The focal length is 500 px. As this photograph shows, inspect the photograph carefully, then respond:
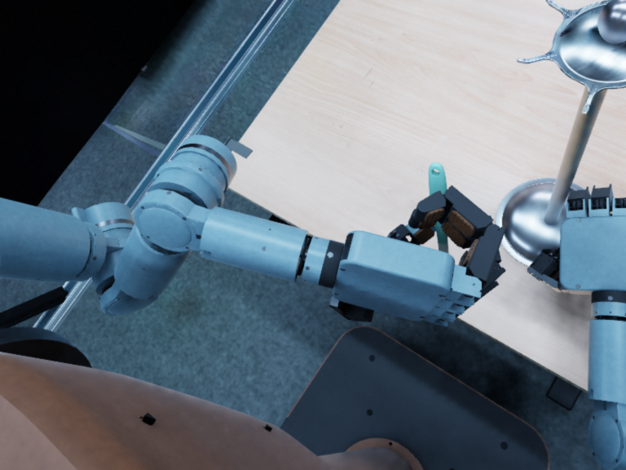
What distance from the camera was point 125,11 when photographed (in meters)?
1.739

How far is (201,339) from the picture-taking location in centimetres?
149.8

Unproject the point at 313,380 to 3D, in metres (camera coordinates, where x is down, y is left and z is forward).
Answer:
(0.314, -0.001, 1.082)

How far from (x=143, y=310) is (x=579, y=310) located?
50.47 inches

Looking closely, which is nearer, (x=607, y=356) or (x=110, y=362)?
(x=607, y=356)

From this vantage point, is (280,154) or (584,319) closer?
(584,319)

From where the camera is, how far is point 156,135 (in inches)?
72.09

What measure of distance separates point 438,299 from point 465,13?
695mm

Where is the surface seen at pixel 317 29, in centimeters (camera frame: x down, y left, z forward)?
(-73.2, -1.6, 179.0)

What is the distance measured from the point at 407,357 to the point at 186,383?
727 mm

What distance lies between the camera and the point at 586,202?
62.6 cm

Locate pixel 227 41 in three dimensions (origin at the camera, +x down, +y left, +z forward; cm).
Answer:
(-73.2, 32.2, 189.4)

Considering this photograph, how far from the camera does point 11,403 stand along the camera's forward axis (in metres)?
0.210

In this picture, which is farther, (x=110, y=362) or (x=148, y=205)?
(x=110, y=362)

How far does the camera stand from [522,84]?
828mm

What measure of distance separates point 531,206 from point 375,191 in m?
0.239

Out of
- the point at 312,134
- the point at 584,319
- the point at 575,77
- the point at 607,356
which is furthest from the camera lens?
the point at 312,134

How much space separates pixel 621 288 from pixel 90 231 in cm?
61.6

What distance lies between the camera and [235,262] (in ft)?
1.438

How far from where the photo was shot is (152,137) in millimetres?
1831

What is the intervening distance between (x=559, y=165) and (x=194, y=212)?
1.919ft

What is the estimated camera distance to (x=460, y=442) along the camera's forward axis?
963 mm

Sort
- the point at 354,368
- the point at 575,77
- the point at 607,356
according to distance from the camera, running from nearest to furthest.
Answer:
the point at 575,77 → the point at 607,356 → the point at 354,368
